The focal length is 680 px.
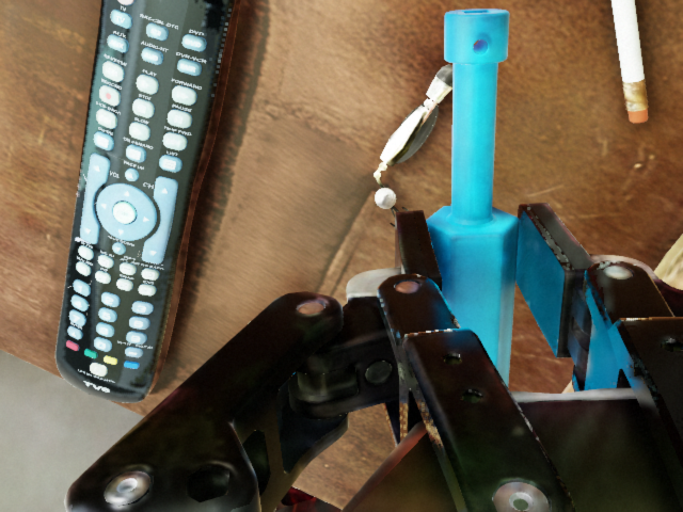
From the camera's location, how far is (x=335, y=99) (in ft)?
0.91

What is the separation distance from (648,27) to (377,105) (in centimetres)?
10.5

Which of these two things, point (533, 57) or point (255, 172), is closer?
point (533, 57)

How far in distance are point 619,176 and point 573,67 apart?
4.9 centimetres

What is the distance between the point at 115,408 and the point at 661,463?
1.624ft

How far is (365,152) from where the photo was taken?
0.937 ft

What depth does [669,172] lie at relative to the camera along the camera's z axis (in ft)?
0.90

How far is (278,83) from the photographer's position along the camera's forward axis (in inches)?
10.95

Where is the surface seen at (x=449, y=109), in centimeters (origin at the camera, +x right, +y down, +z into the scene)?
(4.4, -5.9, 27.3)

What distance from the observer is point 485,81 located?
0.15 m

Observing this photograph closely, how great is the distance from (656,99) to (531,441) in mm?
221

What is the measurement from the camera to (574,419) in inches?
3.70

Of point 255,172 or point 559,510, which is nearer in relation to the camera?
point 559,510

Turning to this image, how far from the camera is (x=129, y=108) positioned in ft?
0.86

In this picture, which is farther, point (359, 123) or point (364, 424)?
point (364, 424)

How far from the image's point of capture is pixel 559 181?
280mm

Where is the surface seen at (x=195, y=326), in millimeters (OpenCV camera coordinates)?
(-72, 35, 335)
